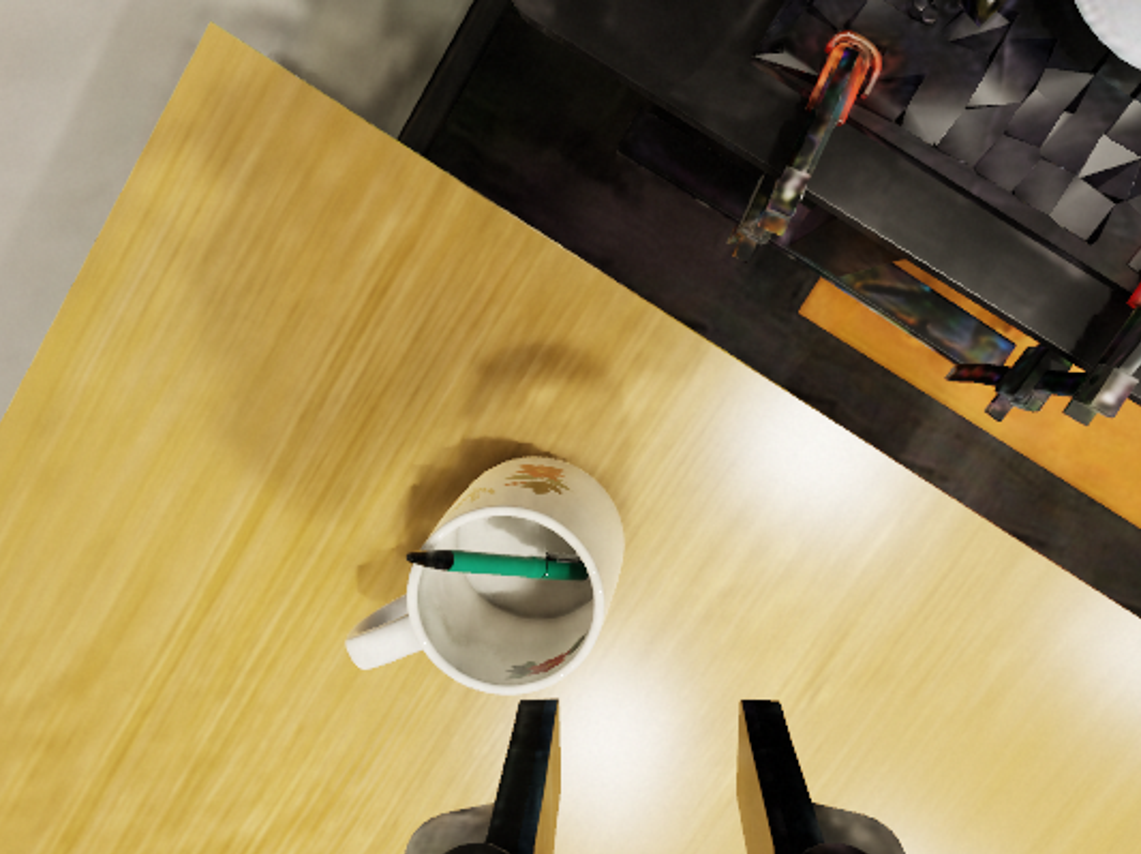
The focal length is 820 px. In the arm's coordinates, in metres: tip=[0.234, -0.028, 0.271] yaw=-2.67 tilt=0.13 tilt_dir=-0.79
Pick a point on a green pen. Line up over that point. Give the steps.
Green pen: at (516, 563)
Spot straight below the gripper: (653, 453)
Offset right in the picture ≈ -0.066 m
Offset up in the picture ≈ -0.043 m
Picture right, in the arm's axes = (cos(yaw), sin(yaw)) = (cos(-2.67), sin(-2.67)) = (-0.891, -0.454)
Picture up, in the arm's axes = (-sin(yaw), cos(yaw)) = (0.454, -0.891)
Move = offset right × picture right + offset up × picture up = -0.066 × (-0.891, -0.454) + (-0.043) × (0.454, -0.891) = (0.039, 0.068) m
Target = tip + move = (0.234, -0.028) + (0.039, 0.068) = (0.273, 0.040) m
Length of the move = √(0.039² + 0.068²) = 0.078 m
Lined up already (within 0.02 m)? 0.078 ≥ 0.02, so no
